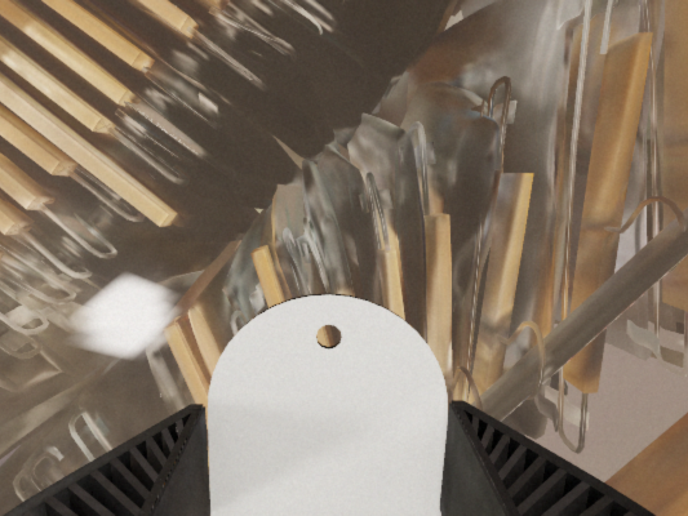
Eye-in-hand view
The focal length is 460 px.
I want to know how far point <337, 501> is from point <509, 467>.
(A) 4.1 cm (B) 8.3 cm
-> (A)
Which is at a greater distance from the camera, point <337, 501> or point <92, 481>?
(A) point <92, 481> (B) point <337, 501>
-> (B)
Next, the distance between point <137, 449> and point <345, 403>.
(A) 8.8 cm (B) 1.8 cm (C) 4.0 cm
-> (C)
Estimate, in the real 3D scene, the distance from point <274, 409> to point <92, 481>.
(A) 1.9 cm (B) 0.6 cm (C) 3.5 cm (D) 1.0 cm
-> (C)
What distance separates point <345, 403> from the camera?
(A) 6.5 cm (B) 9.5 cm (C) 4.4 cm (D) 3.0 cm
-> (B)
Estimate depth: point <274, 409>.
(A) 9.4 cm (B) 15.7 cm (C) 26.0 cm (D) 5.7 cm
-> (A)
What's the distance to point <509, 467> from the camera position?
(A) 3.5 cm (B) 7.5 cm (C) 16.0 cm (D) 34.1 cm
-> (B)
